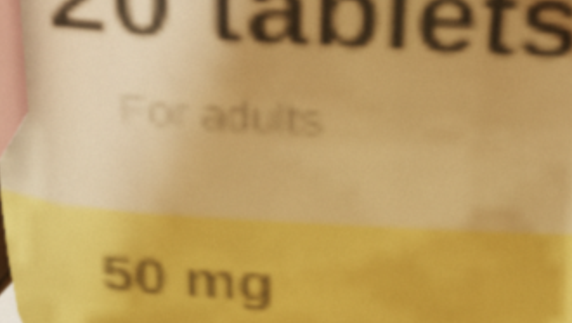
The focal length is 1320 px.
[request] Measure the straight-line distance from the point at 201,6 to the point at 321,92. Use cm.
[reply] 1.1
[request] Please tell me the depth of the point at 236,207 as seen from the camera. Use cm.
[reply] 10.5
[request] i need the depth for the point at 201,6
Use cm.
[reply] 9.8
